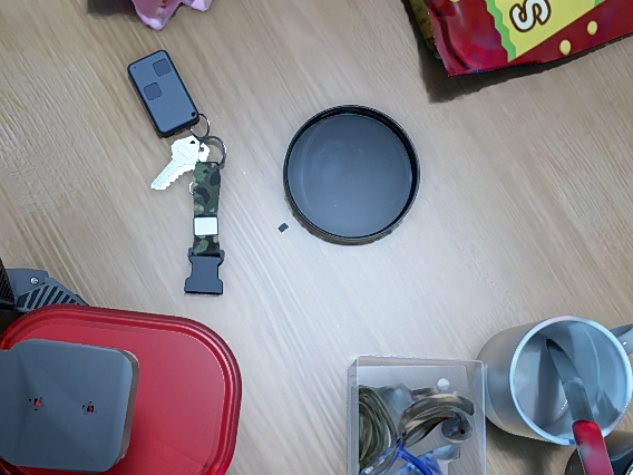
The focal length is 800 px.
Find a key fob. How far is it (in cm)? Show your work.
Pixel: (155, 76)
Edges: (164, 50), (214, 294)
Size in the image = √((214 − 164)² + (294 − 50)²) = 249 px
True size ≈ 18.2 cm
Distance from the camera = focal length × true size / size in the image = 800 × 18.2 / 249 = 58.5 cm
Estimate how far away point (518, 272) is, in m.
0.59
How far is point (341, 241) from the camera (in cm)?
58.1
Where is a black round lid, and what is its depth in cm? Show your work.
Pixel: (368, 186)
Edges: (283, 173), (420, 173)
Size in the image = 420 − 283 = 137 px
True size ≈ 10.0 cm
Distance from the camera = focal length × true size / size in the image = 800 × 10.0 / 137 = 58.4 cm
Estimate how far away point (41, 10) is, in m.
0.59
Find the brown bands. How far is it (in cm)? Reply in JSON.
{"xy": [378, 428], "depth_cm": 55.3}
